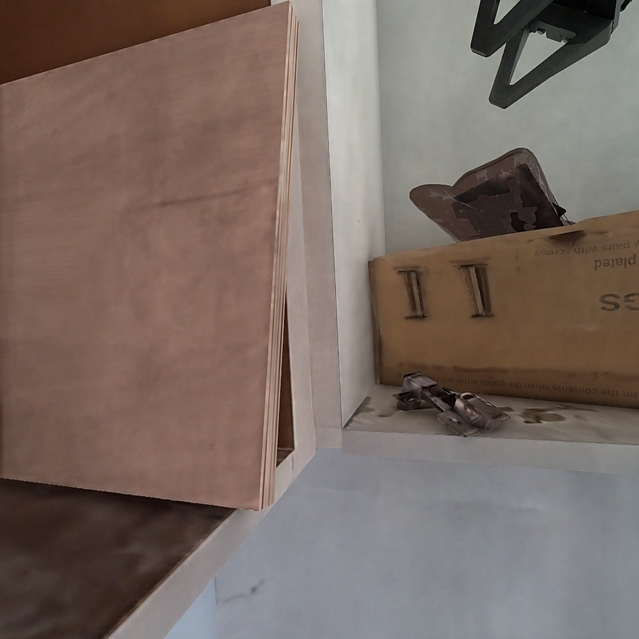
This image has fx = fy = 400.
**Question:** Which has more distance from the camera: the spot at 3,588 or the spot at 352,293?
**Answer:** the spot at 352,293

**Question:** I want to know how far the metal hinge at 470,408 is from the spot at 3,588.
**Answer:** about 0.260 m

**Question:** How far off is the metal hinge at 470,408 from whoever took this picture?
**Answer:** about 0.282 m

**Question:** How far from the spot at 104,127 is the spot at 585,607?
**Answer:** about 0.731 m

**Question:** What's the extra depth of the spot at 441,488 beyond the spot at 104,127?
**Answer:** about 0.303 m

